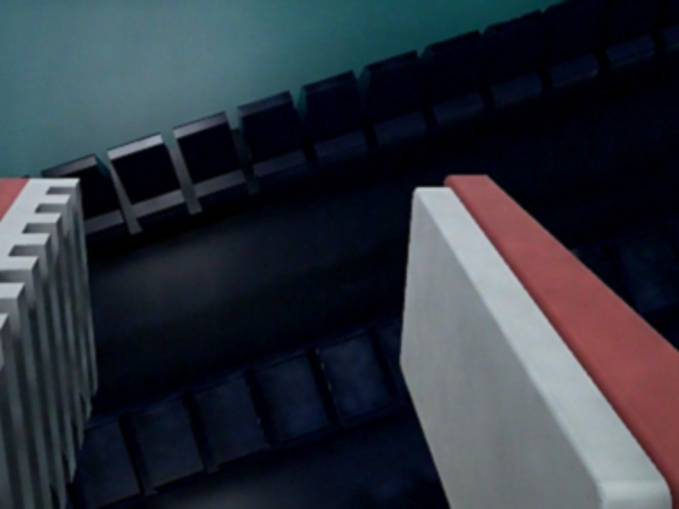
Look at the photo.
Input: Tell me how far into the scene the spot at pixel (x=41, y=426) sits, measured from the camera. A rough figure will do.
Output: It's about 0.05 meters away.
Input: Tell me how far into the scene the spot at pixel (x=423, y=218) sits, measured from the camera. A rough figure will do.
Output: It's about 0.07 meters away.
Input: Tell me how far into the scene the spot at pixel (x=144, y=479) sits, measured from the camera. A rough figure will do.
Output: It's about 0.20 meters away.
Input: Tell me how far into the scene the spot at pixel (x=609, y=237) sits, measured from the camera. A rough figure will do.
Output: It's about 0.23 meters away.
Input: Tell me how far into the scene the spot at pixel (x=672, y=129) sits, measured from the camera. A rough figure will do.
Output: It's about 0.24 meters away.
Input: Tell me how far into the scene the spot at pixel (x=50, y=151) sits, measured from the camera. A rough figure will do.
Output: It's about 0.22 meters away.
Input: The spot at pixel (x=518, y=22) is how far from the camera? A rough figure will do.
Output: I'd estimate 0.20 meters.
